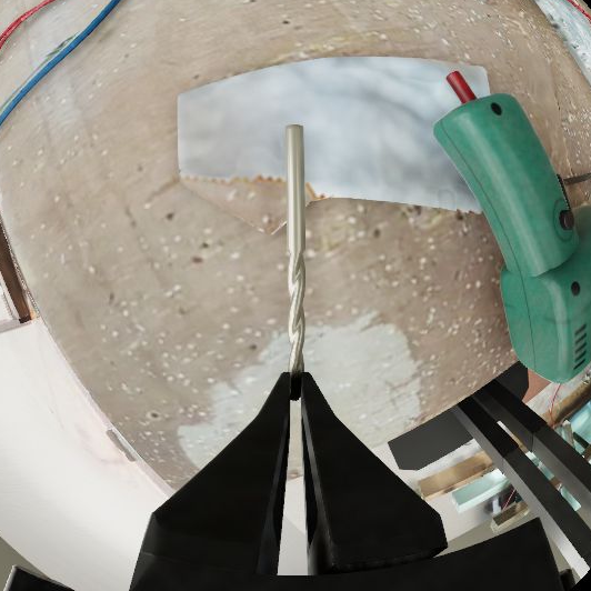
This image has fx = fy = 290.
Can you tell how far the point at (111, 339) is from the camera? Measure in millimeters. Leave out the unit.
135
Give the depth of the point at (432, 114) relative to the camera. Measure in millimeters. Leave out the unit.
110
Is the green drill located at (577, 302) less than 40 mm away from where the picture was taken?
No.
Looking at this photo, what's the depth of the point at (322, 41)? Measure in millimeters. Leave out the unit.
105
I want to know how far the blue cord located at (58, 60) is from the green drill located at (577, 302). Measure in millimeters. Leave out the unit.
305
